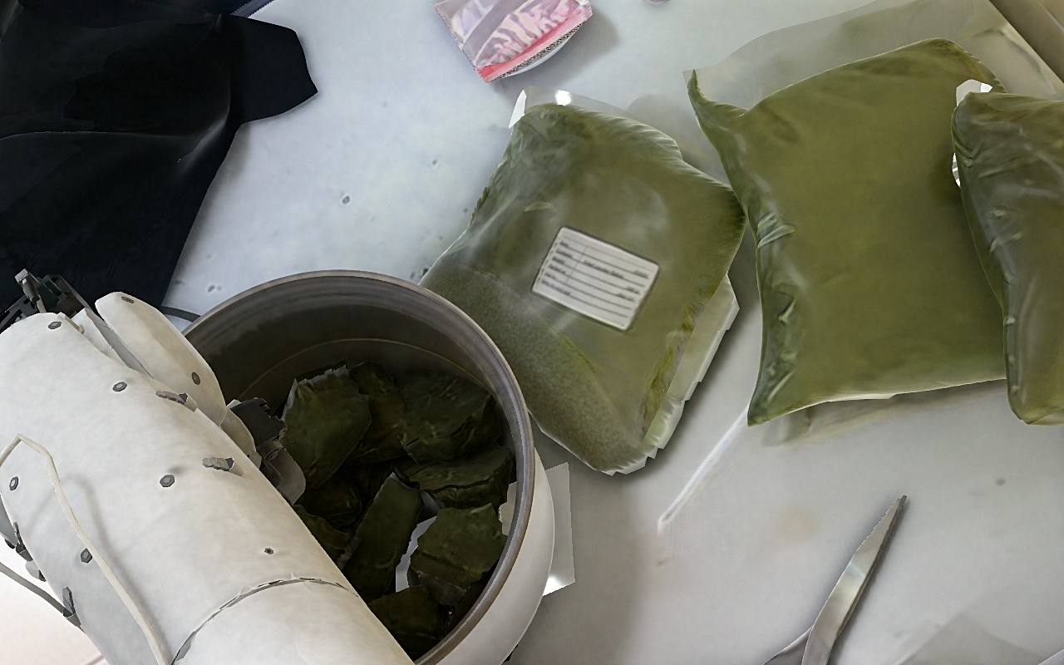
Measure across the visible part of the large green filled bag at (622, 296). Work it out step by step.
Physical size ≈ 16.8 cm
Edge pixels: (472, 215), (717, 348)
Size in the image = √((717 - 472)² + (348 - 215)²) = 279 px
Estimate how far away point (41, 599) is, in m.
2.152
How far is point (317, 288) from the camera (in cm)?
112.0
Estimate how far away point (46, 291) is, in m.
1.007
